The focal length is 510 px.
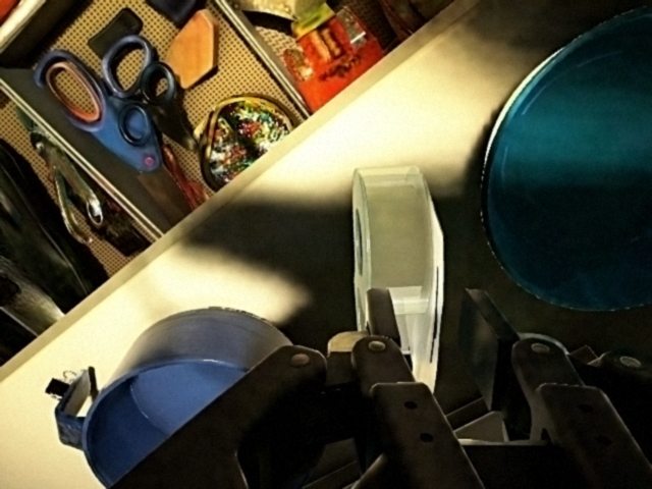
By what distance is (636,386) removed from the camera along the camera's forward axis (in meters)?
0.11

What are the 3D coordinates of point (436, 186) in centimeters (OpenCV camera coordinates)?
(5.1, -2.7, 23.7)

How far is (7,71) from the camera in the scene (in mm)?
365

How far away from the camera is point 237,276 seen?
254 mm

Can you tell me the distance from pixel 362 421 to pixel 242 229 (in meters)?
0.14

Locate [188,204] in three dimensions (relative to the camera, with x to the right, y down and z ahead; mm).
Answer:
(-111, -33, 416)

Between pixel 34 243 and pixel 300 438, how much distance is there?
0.38 metres

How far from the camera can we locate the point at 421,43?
21.5 centimetres

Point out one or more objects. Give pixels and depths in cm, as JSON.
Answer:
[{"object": "small dark scissors", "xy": [159, 110], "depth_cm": 38.3}, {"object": "orange eraser", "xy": [196, 62], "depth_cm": 38.1}]

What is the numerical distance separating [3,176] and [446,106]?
342 mm

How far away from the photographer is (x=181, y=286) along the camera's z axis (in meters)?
0.26

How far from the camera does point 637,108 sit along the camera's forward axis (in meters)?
0.22

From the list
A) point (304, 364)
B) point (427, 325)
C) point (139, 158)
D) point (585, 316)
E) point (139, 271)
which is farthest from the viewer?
point (139, 158)

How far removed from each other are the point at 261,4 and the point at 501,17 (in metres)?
0.20

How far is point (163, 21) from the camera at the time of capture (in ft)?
1.25

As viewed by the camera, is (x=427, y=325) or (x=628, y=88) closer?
(x=427, y=325)

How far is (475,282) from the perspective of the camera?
261 millimetres

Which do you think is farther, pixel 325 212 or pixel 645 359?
pixel 325 212
